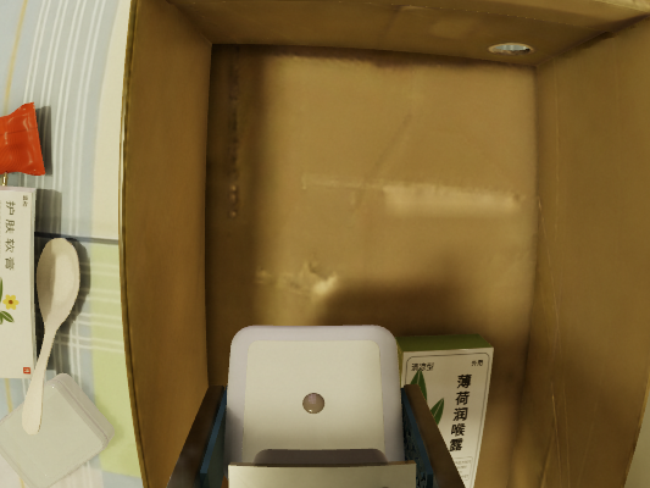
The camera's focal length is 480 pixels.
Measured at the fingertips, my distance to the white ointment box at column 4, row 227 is 21 centimeters.
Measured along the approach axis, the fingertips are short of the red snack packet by 11 centimeters.
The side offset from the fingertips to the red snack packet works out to 19 centimeters left.
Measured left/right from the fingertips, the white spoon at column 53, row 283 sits 17 centimeters left.
